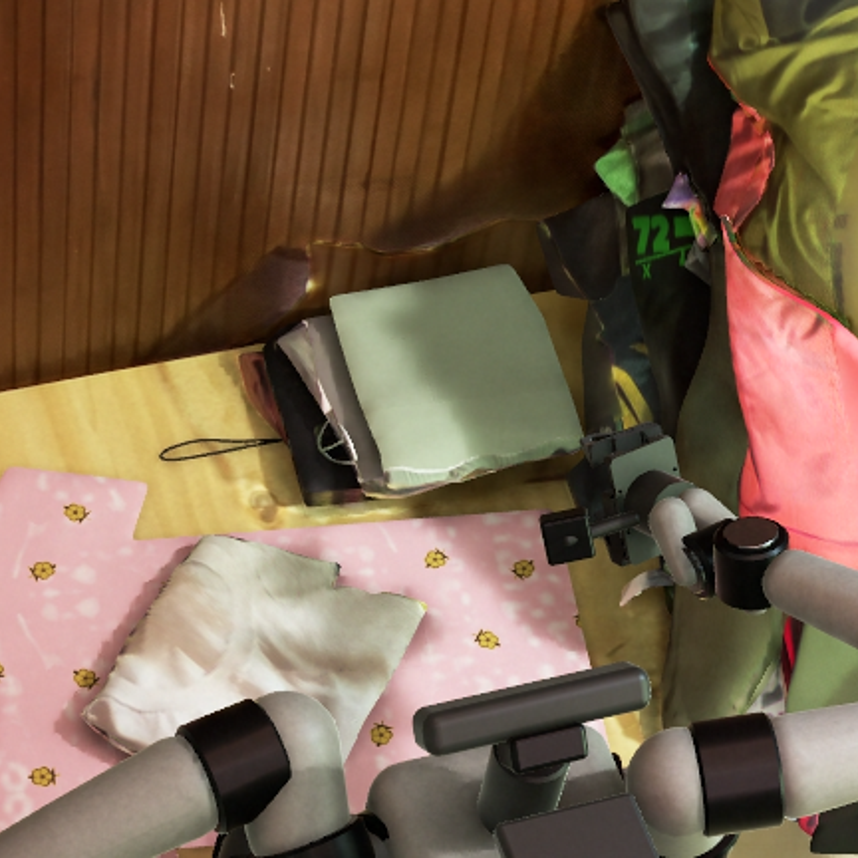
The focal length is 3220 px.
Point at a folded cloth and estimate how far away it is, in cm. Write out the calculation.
Location: (461, 380)
Endpoints: (357, 399), (553, 350)
Size in the image = sqrt((553 - 357)**2 + (399 - 350)**2) = 202 px
True size ~ 20.4 cm
Depth = focal length * true size / size in the image = 3220 * 20.4 / 202 = 325.2 cm
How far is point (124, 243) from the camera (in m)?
3.018
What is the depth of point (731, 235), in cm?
290.3
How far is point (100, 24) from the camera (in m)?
2.779
